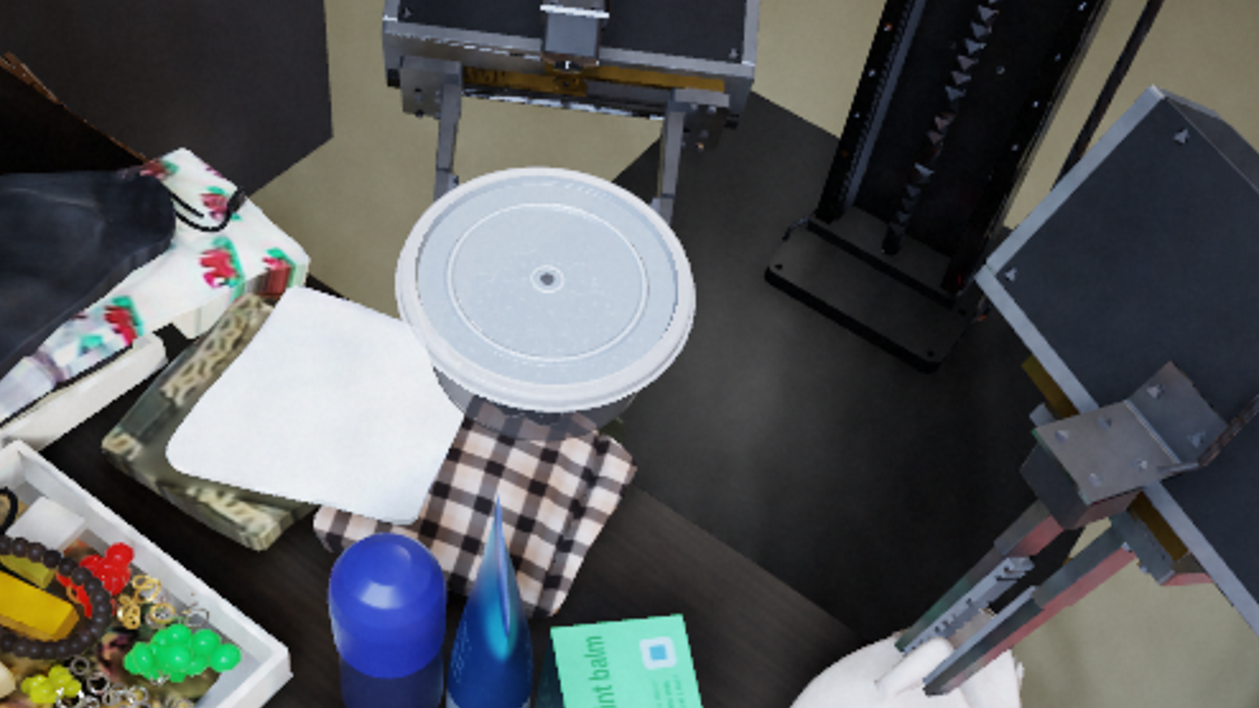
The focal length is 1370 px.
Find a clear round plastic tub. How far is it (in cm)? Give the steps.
Position in the image: (574, 286)
Edge pixels: (444, 391), (638, 198)
Span in pixels = √((638 - 444)² + (391 - 198)²) = 274 px
Real span ≈ 11.1 cm
Depth = focal length × real span / span in pixels = 1370 × 11.1 / 274 = 55.5 cm
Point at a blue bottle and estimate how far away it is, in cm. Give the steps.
Position in the image: (373, 696)
Edge pixels: (341, 695), (443, 690)
Span in pixels = √((443 - 341)² + (695 - 690)²) = 102 px
Real span ≈ 4.0 cm
Depth = focal length × real span / span in pixels = 1370 × 4.0 / 102 = 53.7 cm
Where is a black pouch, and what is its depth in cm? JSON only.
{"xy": [52, 255], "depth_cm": 61.3}
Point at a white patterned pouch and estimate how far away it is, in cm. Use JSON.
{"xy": [177, 278], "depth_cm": 63.9}
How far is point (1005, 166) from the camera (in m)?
1.003
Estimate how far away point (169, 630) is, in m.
0.542
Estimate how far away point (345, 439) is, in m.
0.597
